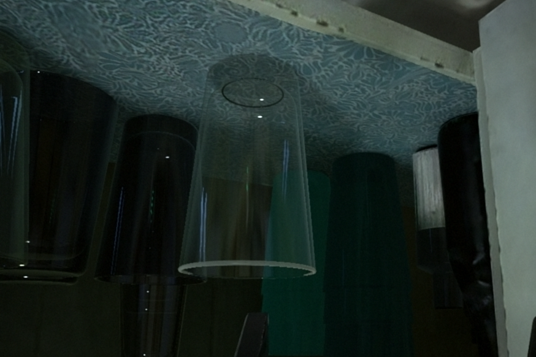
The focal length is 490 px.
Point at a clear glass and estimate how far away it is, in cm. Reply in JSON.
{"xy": [252, 123], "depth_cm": 29.6}
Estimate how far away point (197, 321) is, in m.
0.53
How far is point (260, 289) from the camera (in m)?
0.57
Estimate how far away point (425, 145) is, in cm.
47.1
